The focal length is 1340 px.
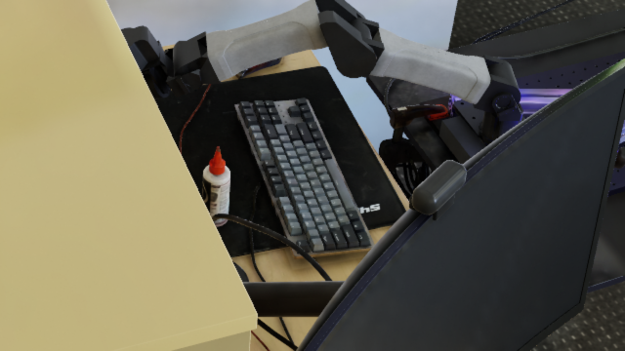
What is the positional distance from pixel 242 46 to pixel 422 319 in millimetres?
703

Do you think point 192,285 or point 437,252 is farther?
point 437,252

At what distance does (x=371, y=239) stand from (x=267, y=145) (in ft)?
0.832

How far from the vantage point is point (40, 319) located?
945 mm

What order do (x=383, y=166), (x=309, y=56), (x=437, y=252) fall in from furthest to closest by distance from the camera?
(x=309, y=56), (x=383, y=166), (x=437, y=252)

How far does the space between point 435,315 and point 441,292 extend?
1.18 inches

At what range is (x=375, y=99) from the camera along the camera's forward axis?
126.08 inches

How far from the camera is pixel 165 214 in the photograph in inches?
40.50

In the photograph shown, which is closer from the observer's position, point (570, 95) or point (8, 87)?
point (8, 87)

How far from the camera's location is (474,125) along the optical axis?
2.265 meters

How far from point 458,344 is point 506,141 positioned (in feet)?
0.934

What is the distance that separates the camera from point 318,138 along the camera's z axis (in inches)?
86.89

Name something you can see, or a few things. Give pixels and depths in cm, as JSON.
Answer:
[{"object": "black cable", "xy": [282, 340], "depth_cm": 159.8}]

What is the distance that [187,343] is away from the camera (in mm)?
955

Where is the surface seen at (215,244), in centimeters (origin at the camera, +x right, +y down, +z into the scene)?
(-7.3, 5.2, 101.0)

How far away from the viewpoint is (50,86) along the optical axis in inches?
44.37

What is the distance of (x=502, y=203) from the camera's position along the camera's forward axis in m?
1.513

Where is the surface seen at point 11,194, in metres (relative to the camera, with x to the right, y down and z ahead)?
(-0.232, 0.015, 1.032)
